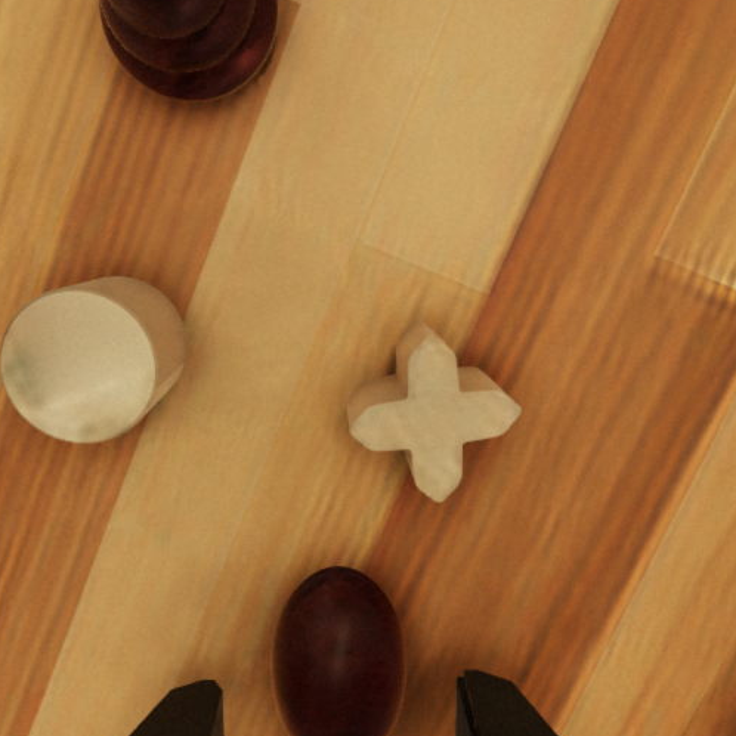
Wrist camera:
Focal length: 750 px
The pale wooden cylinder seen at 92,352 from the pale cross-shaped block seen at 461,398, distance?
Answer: roughly 6.9 cm
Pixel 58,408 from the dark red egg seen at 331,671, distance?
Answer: roughly 8.2 cm
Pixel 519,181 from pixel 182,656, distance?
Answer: roughly 13.4 cm
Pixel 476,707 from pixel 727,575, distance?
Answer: roughly 7.4 cm
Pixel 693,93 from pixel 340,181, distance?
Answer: roughly 7.6 cm
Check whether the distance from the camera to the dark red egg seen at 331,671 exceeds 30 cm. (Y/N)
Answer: N
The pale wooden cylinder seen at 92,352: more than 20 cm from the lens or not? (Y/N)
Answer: N
